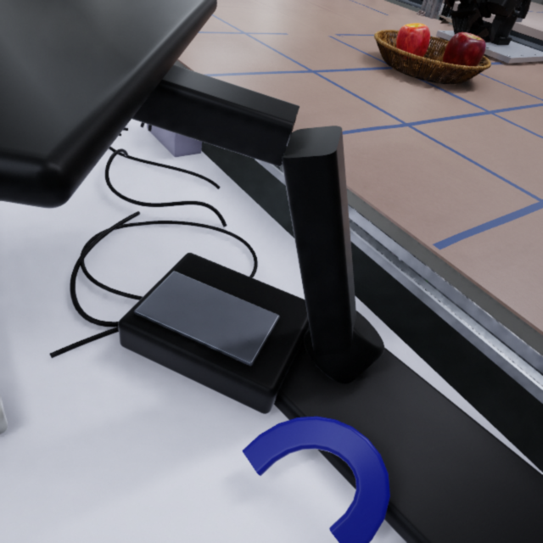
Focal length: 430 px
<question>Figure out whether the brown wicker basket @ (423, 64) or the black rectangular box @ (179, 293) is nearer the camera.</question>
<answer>The black rectangular box</answer>
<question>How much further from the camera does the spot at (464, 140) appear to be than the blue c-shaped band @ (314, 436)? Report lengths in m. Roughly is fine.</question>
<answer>0.37 meters</answer>
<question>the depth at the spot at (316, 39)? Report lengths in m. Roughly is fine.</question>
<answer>1.02 meters</answer>
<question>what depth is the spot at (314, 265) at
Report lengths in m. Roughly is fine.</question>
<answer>0.31 meters</answer>
